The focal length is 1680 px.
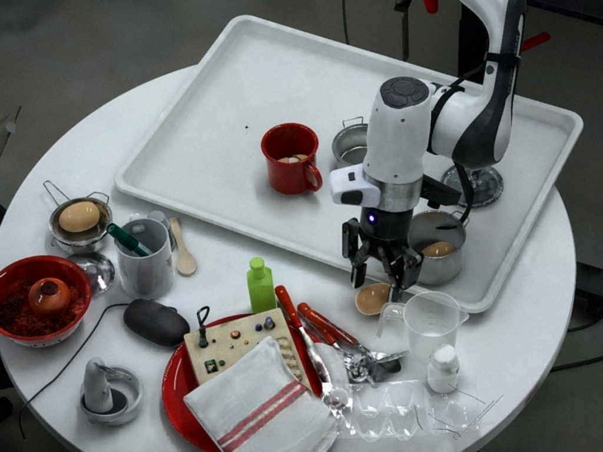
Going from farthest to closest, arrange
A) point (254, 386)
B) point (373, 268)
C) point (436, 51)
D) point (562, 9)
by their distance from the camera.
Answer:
point (436, 51) > point (562, 9) > point (373, 268) > point (254, 386)

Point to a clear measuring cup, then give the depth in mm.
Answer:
[420, 316], 2471 mm

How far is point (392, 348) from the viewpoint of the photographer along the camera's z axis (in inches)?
97.88

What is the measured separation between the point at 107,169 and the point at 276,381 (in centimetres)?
57.6

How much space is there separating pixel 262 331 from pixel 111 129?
54.5cm

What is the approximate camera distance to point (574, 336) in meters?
3.390

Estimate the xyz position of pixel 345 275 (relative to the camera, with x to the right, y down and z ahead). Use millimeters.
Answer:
(67, 76, 2582)

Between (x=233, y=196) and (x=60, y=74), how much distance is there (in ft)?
4.545

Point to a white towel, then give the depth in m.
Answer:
[287, 412], 2.339 m

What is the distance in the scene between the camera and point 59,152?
278.4 cm

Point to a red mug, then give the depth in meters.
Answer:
(303,171), 2.648 meters

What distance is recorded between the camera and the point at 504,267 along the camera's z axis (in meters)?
2.537

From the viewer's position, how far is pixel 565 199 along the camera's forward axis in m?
3.631

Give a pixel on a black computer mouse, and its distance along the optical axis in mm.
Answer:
[148,326], 2494 mm

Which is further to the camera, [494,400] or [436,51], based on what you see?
[436,51]

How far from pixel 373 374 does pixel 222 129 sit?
56.3cm

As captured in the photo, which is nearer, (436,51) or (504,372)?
(504,372)

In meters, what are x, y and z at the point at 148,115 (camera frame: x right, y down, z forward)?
(-0.257, -0.186, 2.829)

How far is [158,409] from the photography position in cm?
243.5

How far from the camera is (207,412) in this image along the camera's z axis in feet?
7.679

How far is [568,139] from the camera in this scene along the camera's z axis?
8.869 ft
